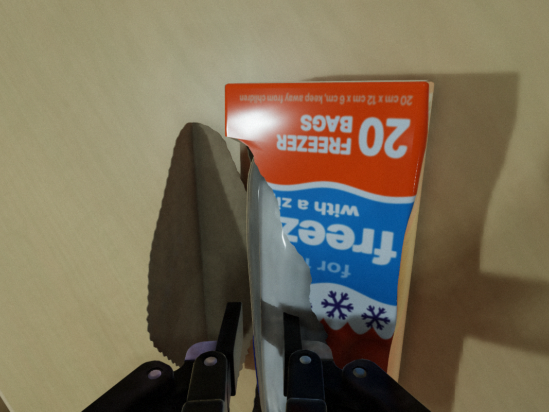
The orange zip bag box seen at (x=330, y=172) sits 135 millimetres from the camera.
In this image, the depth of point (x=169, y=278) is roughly 188 millimetres.
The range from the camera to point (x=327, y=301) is 148 millimetres.
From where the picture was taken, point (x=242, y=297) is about 218 millimetres away.
